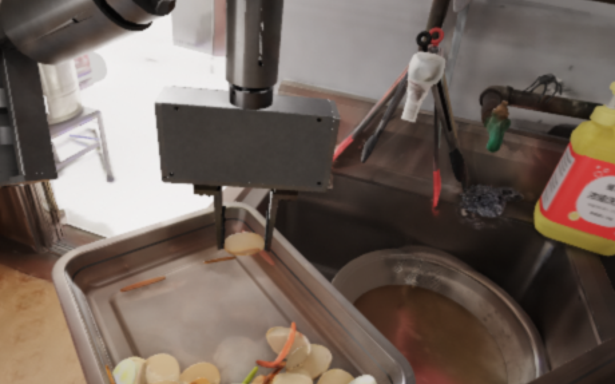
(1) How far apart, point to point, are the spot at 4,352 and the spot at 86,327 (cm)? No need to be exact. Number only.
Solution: 123
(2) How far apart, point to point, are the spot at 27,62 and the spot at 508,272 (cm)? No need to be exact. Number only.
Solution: 83
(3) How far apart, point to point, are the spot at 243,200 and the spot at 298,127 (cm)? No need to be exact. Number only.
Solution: 34
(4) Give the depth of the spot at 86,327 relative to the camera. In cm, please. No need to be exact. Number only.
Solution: 39
